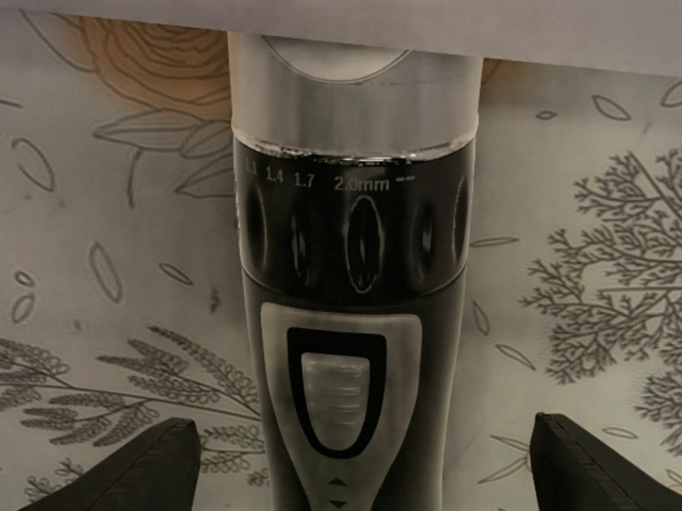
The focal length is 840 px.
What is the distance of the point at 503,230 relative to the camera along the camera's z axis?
0.519 feet

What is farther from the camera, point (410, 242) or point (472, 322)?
point (472, 322)

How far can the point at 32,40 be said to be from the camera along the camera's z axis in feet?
0.47

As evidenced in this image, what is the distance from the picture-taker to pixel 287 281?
0.12 m

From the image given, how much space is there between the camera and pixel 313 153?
110 millimetres

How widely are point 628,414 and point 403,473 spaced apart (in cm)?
6.5

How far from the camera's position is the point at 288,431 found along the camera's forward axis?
133mm

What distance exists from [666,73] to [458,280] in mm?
42

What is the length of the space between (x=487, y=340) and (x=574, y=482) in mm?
53

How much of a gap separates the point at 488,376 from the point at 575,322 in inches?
0.83

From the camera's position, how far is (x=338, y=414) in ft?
0.41

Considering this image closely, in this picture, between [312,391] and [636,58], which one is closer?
[636,58]

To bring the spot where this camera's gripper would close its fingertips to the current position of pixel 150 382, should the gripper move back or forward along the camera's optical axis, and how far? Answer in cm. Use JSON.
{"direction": "forward", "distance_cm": 3.5}

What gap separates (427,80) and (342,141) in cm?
1.3

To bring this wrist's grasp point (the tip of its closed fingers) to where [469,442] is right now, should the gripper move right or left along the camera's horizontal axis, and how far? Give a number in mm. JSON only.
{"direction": "right", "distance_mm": 24}

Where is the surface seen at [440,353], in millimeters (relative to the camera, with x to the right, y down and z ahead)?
(15, 15, 129)

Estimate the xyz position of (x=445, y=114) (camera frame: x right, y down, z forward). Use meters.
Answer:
(0.014, -0.019, 0.111)

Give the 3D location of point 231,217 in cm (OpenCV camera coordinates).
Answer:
(-2.0, -0.7, 15.9)

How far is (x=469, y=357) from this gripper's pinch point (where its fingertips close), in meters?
0.04

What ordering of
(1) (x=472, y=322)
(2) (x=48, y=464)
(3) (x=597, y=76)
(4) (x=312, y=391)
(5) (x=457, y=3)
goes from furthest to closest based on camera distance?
(2) (x=48, y=464)
(1) (x=472, y=322)
(3) (x=597, y=76)
(4) (x=312, y=391)
(5) (x=457, y=3)

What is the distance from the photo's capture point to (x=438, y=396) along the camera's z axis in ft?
0.44

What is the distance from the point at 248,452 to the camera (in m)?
0.18

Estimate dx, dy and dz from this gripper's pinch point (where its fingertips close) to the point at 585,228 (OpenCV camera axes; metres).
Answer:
(0.042, -0.031, 0.015)

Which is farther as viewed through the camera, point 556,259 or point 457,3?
point 556,259

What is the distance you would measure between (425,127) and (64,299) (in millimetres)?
92

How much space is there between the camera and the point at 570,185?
0.15m

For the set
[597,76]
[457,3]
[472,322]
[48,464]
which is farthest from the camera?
[48,464]
